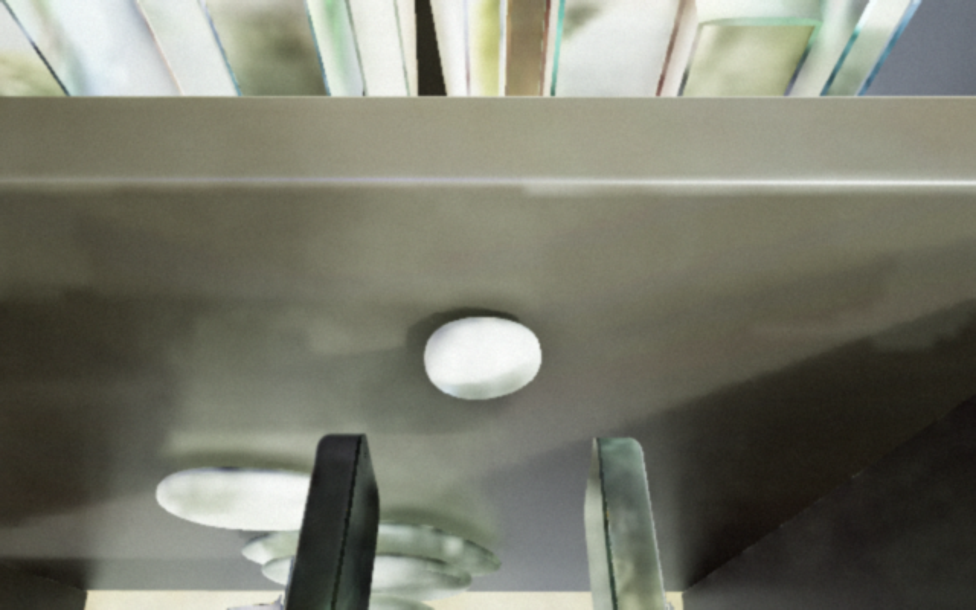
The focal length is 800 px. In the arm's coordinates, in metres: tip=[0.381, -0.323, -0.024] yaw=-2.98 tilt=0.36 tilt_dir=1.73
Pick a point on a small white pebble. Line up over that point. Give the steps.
Small white pebble: pixel (476, 345)
Going straight down, the gripper lands at: (480, 365)
Offset right in the image ≈ -0.002 m
Offset up in the image ≈ 0.002 m
Image right, in the arm's axes = (cos(yaw), sin(yaw)) = (cos(-2.98), sin(-2.98)) = (-0.987, -0.161)
Image up, in the arm's axes = (-sin(yaw), cos(yaw)) = (0.161, -0.987)
Move = offset right × image right + offset up × image up = -0.002 × (-0.987, -0.161) + 0.002 × (0.161, -0.987) = (0.002, -0.002) m
Target = tip + move = (0.381, -0.323) + (0.002, -0.002) = (0.383, -0.325) m
Length of the move = √(0.002² + (-0.002)²) = 0.003 m
Lined up to begin with (within 0.02 m)? 0.003 < 0.02, so yes
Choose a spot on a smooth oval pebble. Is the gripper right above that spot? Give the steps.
Smooth oval pebble: pixel (237, 493)
Going straight down, the gripper lands at: (480, 365)
Offset right in the image ≈ -0.067 m
Offset up in the image ≈ -0.088 m
Image right, in the arm's axes = (cos(yaw), sin(yaw)) = (cos(-2.98), sin(-2.98)) = (-0.987, -0.161)
Image up, in the arm's axes = (-sin(yaw), cos(yaw)) = (0.161, -0.987)
Move = offset right × image right + offset up × image up = -0.067 × (-0.987, -0.161) + (-0.088) × (0.161, -0.987) = (0.052, 0.098) m
Target = tip + move = (0.381, -0.323) + (0.052, 0.098) = (0.433, -0.225) m
Length of the move = √(0.052² + 0.098²) = 0.111 m
Lined up (within 0.02 m)? 0.111 ≥ 0.02, so no
